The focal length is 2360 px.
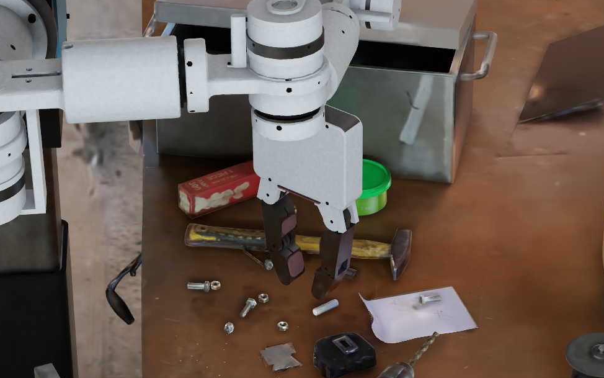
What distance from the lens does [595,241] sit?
3395 mm

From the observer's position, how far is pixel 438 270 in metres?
3.336

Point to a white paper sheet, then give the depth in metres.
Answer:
[448, 317], 3.238 metres

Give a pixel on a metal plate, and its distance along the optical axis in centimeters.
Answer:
(570, 64), 381.3 centimeters

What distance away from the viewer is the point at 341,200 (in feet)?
10.144

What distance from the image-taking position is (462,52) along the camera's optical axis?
11.464 feet

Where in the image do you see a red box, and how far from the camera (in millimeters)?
[217, 187], 3451 millimeters

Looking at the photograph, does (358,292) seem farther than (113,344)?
No

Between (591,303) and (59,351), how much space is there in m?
0.740

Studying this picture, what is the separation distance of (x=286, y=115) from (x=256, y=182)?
0.832m

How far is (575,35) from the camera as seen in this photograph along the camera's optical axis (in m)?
3.894

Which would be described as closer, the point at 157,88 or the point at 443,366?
the point at 157,88

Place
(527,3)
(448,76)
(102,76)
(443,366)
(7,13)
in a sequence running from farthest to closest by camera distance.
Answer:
(527,3)
(448,76)
(443,366)
(7,13)
(102,76)

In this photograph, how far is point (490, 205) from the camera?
136.87 inches

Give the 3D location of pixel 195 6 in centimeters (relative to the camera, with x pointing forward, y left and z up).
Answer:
(346.5, 15.7, 26.7)

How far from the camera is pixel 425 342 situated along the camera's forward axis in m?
3.120

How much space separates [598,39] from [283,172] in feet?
3.054

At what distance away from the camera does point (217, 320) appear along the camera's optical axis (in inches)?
127.42

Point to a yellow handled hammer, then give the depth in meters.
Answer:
[253, 238], 3.365 meters

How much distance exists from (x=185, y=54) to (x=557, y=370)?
0.786 meters

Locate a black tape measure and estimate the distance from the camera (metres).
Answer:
(330, 350), 3.128 metres

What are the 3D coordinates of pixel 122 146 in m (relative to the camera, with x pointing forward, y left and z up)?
(4.984, 0.379, 0.090)
